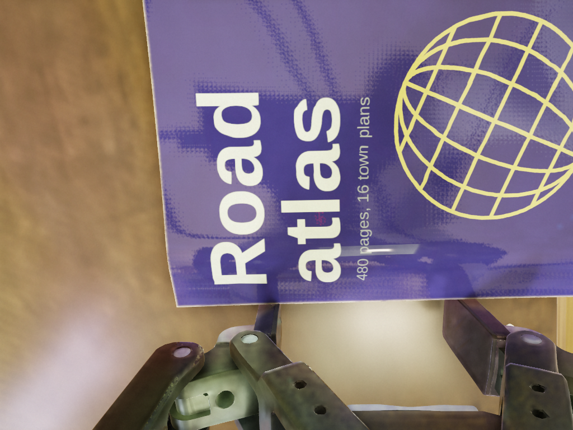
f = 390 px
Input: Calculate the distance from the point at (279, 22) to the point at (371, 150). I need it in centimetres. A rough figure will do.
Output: Just about 5 centimetres.
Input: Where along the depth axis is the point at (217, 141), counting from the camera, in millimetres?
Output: The point at (217, 141) sits about 123 millimetres away.
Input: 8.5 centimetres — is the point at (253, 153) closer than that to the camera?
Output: no
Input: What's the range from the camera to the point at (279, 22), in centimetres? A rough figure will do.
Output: 12 centimetres or so.
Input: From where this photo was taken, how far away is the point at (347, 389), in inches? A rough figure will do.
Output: I'd estimate 7 inches.
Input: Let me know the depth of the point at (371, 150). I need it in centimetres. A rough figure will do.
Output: Its depth is about 12 centimetres.
